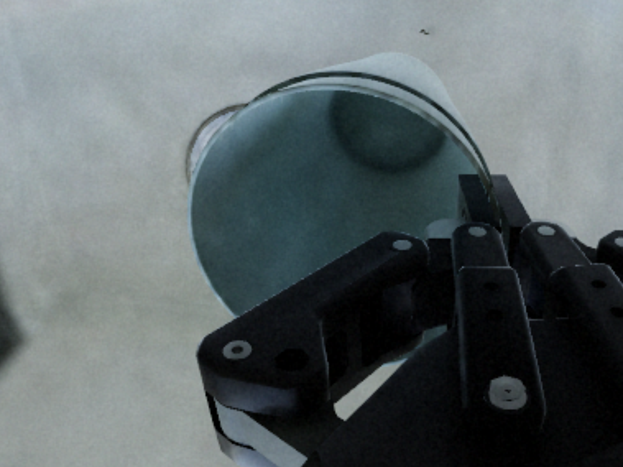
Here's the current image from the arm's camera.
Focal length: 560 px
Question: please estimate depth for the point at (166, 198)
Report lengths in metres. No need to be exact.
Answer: Roughly 0.44m from the viewpoint.

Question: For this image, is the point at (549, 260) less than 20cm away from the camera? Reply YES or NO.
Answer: YES

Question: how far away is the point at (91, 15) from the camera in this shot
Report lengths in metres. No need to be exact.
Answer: The depth is 0.38m.

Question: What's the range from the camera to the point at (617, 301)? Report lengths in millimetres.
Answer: Roughly 90mm from the viewpoint.

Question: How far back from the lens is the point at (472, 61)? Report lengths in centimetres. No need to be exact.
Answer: I'd say 33cm.

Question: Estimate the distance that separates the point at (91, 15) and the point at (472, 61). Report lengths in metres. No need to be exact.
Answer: They're about 0.28m apart.

